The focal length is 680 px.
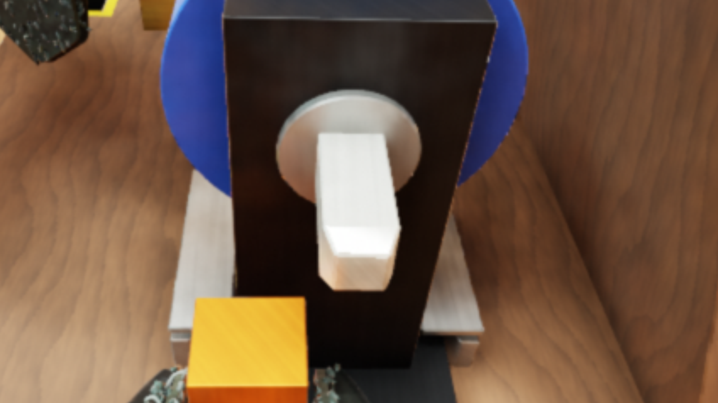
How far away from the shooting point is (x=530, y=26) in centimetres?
17.0

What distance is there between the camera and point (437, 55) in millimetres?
77

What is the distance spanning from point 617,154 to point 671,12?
33mm

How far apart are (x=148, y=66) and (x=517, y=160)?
109 mm

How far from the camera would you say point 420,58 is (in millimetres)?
77

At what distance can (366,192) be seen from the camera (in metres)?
0.074

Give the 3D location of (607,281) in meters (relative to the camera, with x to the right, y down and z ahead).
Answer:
(0.049, 0.016, 0.140)

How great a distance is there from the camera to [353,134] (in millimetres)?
81

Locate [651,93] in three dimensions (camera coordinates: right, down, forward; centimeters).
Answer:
(4.4, -1.6, 10.8)

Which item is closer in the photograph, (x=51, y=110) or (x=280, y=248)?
(x=280, y=248)

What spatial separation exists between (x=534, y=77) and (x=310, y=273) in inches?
3.84

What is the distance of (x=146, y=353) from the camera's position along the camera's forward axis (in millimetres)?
125

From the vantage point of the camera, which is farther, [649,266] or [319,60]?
[649,266]

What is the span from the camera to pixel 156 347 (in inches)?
4.96

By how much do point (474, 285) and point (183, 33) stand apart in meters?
0.086

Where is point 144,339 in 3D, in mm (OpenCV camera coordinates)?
(-41, 27, 127)

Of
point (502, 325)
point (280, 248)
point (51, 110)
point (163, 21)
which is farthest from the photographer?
point (163, 21)

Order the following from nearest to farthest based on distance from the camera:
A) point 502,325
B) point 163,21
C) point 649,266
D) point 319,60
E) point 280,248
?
point 319,60, point 280,248, point 649,266, point 502,325, point 163,21

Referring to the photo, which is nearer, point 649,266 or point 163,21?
point 649,266

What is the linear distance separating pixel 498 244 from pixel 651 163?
0.049m

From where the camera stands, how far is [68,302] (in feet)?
0.432

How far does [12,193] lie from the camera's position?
152 mm

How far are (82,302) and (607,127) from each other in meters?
0.106
